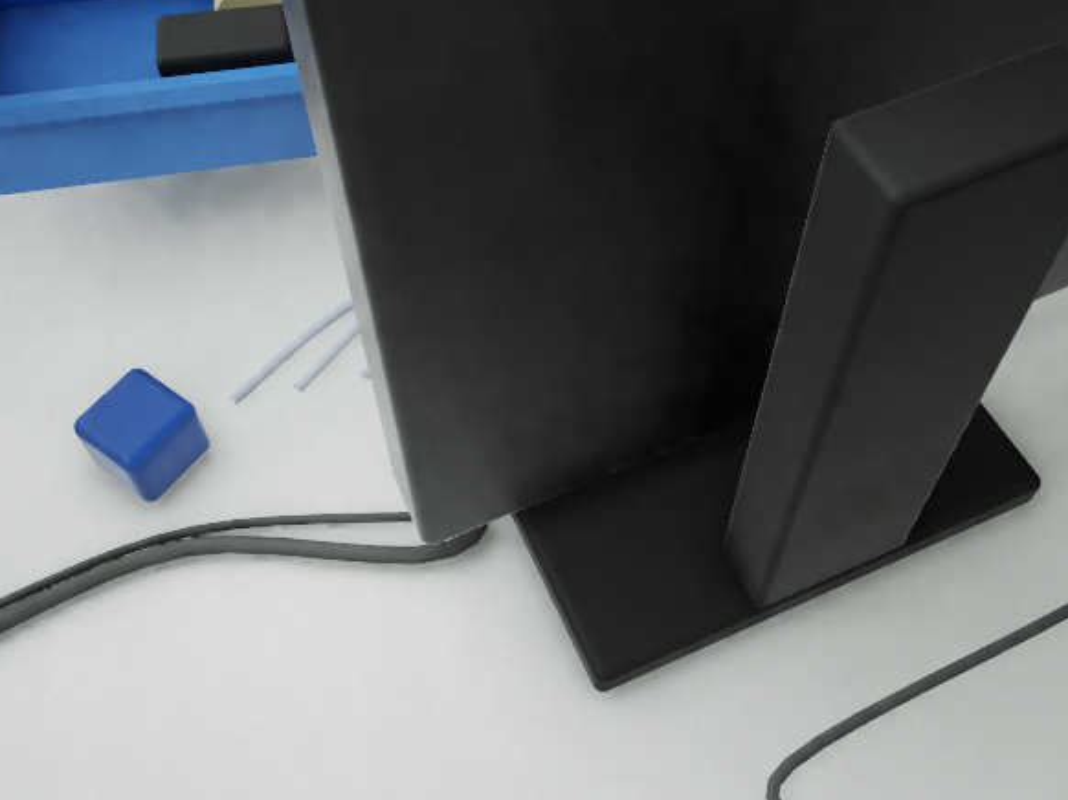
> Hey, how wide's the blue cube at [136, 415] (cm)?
5.6
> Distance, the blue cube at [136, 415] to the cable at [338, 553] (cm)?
12.1
